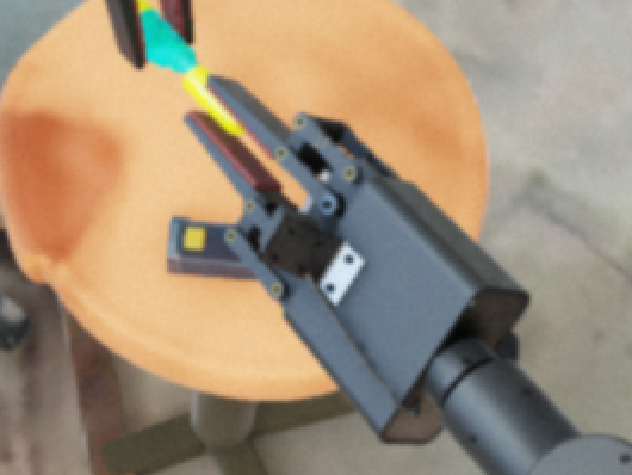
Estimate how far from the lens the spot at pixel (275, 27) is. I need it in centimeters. 122.1 cm
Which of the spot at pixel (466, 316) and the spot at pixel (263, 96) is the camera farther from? the spot at pixel (263, 96)
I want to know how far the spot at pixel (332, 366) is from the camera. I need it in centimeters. 91.1 cm
